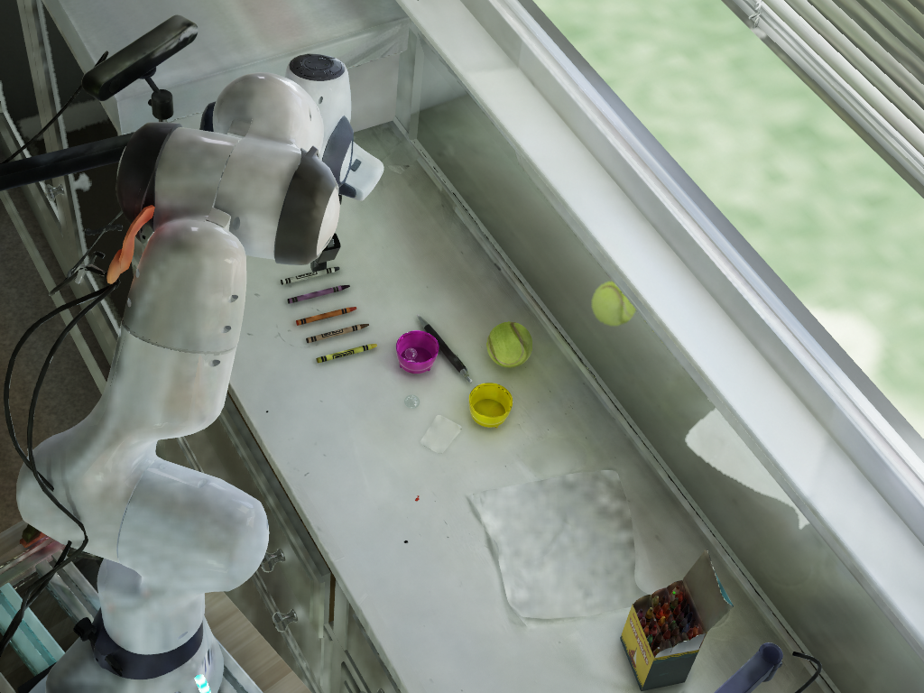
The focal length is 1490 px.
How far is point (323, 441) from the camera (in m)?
1.97
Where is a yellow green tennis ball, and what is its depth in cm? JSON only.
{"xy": [512, 343], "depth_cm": 202.5}
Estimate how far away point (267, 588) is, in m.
2.31
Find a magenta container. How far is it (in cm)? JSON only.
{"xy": [420, 346], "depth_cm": 206.9}
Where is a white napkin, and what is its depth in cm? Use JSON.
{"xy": [561, 563], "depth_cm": 187.5}
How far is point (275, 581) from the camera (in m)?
2.25
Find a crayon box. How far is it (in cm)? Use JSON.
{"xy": [699, 606], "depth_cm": 170.6}
